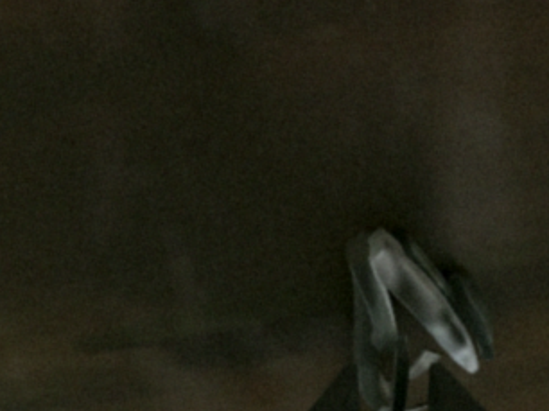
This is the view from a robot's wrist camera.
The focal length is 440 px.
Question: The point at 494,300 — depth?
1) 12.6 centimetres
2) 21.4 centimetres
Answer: 1

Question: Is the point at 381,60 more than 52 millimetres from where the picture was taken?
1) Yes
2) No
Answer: 1

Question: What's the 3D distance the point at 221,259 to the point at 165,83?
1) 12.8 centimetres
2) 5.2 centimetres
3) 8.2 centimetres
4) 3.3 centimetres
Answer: 2

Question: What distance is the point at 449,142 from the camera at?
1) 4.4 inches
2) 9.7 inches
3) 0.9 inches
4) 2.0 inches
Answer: 1

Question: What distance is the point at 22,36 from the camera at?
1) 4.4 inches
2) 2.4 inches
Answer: 1

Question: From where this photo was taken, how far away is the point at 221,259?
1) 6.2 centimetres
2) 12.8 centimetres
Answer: 2

